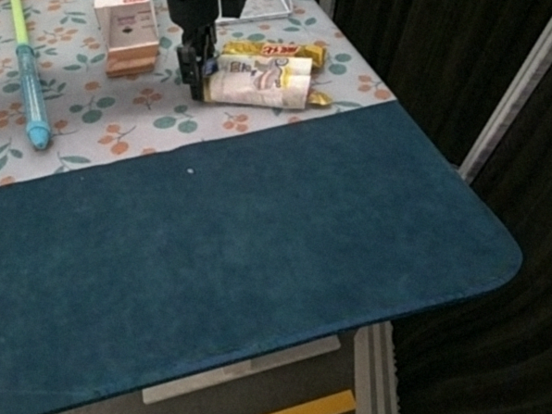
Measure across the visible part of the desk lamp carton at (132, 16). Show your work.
Physical size ≈ 11.1 cm
Edges: (99, 23), (154, 13)
Size in pixels = √((154 - 99)² + (23 - 13)²) = 56 px
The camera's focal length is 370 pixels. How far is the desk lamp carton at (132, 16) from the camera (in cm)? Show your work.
Depth = focal length · physical size / size in pixels = 370 · 11.1 / 56 = 73.3 cm
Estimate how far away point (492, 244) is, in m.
0.446
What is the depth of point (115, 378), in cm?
37.0
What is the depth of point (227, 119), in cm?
60.0
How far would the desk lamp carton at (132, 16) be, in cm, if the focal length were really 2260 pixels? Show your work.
Depth = focal length · physical size / size in pixels = 2260 · 11.1 / 56 = 448.0 cm
